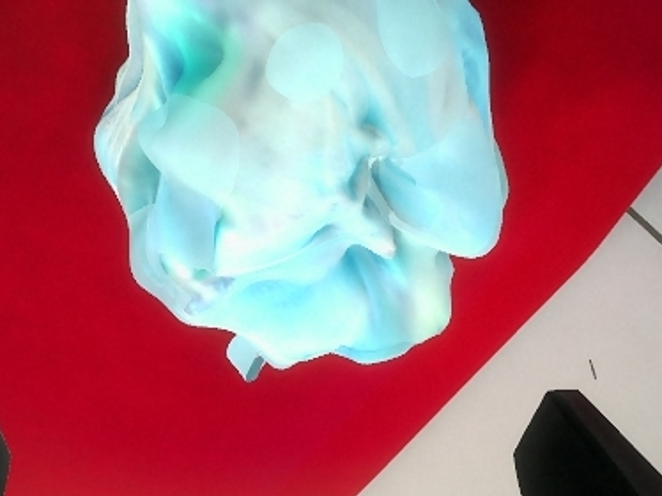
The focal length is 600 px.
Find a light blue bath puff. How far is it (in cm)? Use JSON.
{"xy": [361, 197], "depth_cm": 17.1}
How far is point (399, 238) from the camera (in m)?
0.190
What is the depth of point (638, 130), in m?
0.302
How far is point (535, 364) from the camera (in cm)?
39.5
